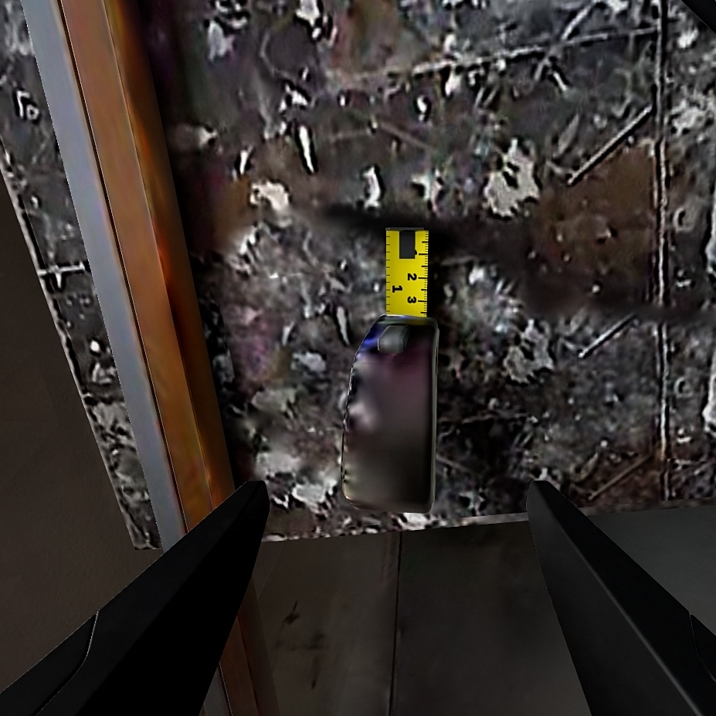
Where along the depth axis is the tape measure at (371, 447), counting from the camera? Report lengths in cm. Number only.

11.0

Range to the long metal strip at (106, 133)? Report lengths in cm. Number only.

13.8

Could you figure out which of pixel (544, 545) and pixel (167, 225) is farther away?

pixel (167, 225)

